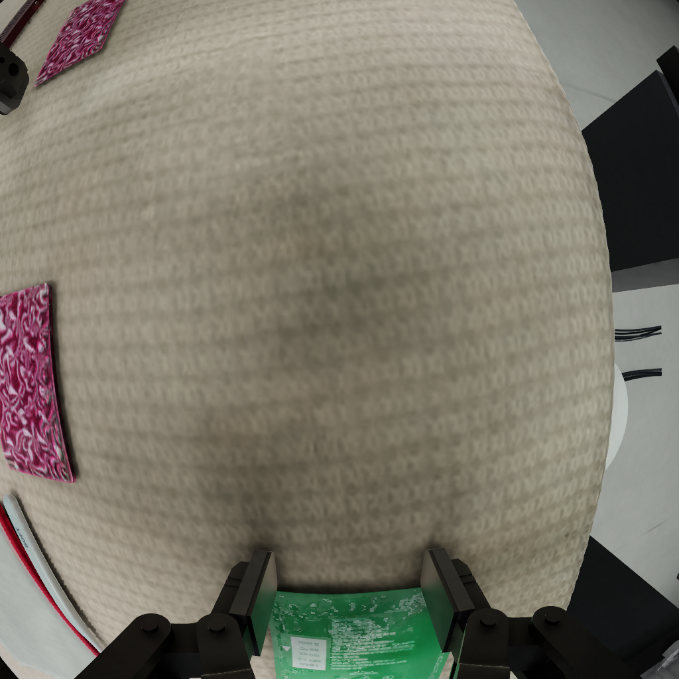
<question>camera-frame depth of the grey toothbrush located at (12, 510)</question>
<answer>Approximately 10.1 centimetres.</answer>
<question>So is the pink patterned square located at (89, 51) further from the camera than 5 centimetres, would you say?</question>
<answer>yep</answer>
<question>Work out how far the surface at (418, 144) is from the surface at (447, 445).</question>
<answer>That's roughly 10.7 centimetres.</answer>
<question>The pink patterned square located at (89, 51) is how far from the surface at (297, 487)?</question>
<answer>Just about 24.8 centimetres.</answer>
